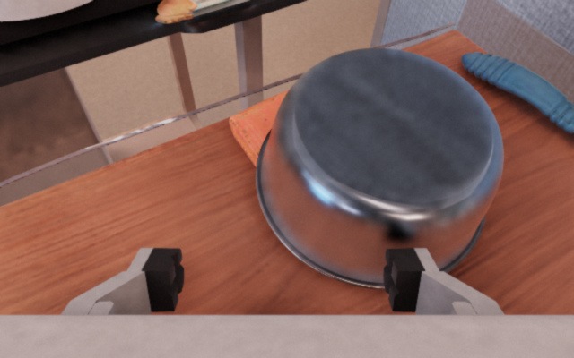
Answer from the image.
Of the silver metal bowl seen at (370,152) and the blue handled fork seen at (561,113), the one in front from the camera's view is the silver metal bowl.
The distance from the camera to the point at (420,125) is 177 mm.
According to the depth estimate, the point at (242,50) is 507 mm from the camera.
